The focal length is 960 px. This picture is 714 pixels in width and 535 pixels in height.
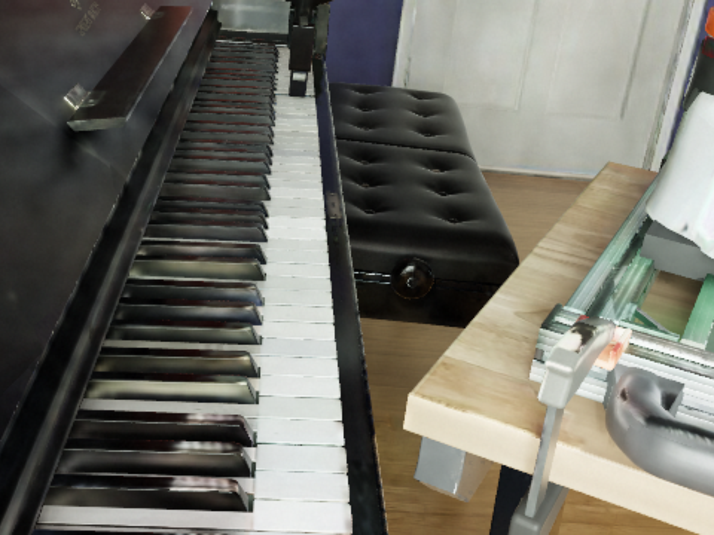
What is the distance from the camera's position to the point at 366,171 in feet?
5.837

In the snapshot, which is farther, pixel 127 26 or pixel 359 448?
pixel 127 26

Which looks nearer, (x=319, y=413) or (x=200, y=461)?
(x=200, y=461)

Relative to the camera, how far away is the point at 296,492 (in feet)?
1.570

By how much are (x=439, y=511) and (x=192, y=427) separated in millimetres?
1246

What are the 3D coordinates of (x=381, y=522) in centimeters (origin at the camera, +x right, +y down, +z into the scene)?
(1.3, 13.1, 49.1)

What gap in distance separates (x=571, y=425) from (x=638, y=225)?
0.281m

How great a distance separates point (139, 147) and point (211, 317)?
0.550 feet

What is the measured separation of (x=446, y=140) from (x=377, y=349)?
0.505 meters

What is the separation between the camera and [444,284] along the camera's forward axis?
1.569m

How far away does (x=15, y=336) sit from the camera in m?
0.430

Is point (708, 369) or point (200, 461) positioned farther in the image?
point (708, 369)

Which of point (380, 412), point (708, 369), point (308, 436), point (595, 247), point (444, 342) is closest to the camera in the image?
point (308, 436)

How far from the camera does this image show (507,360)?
0.643 metres

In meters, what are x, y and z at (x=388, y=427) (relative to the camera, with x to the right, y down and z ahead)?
(0.063, 0.318, 1.902)

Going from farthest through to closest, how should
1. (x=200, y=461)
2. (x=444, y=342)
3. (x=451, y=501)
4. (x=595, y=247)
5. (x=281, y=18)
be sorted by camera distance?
(x=444, y=342), (x=451, y=501), (x=281, y=18), (x=595, y=247), (x=200, y=461)

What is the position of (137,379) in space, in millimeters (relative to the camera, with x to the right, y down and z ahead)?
(-125, 64, 542)

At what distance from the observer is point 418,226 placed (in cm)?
155.2

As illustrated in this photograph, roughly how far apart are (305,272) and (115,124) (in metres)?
0.179

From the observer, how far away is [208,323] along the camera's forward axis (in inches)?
24.08

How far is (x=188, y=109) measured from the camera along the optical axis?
103.6 cm

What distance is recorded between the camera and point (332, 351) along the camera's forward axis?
0.611 m

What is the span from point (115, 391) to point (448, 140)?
1.556 m
